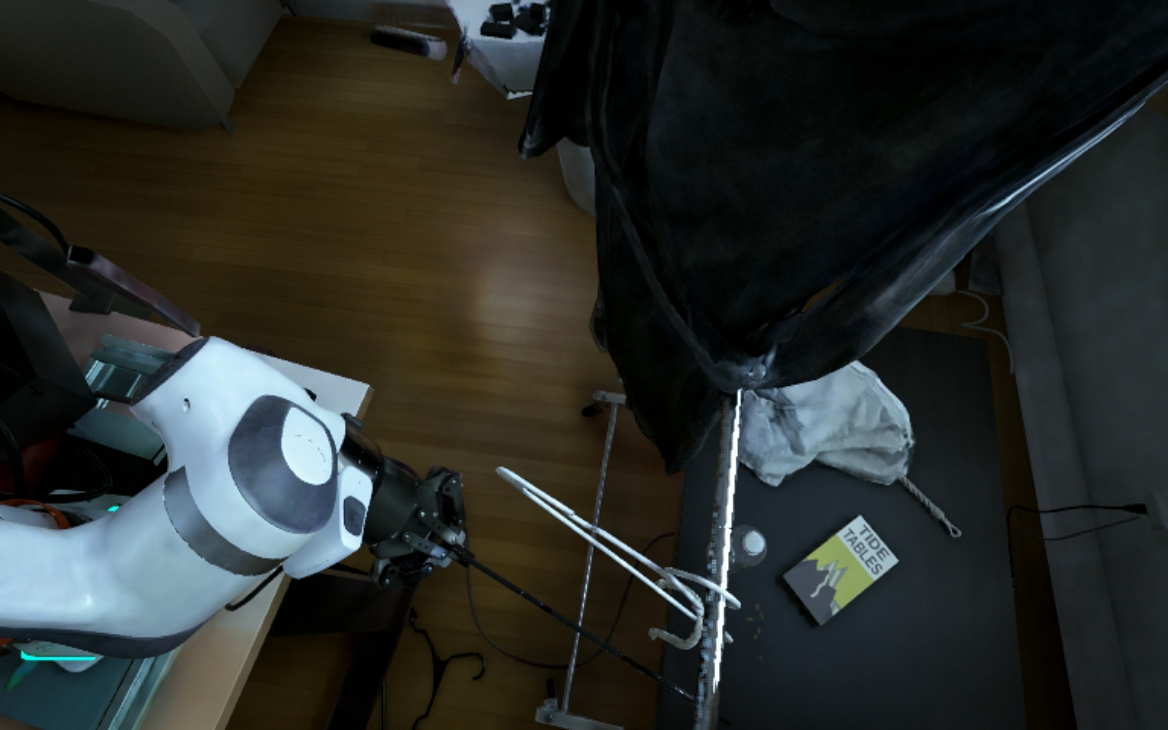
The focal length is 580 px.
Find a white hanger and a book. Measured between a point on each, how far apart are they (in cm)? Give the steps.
White hanger: at (516, 479), depth ≈ 68.2 cm
Book: at (834, 574), depth ≈ 95.1 cm
Difference in the image plane ≈ 53.3 cm
Depth difference = 95.1 − 68.2 = 26.9 cm
Distance = √(difference in the image plane² + depth difference²) = √(53.3² + 26.9²) = 59.7 cm
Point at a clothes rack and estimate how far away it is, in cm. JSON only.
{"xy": [715, 555], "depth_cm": 58.4}
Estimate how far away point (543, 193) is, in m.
1.844
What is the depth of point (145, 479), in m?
0.705
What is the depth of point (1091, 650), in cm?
126.1
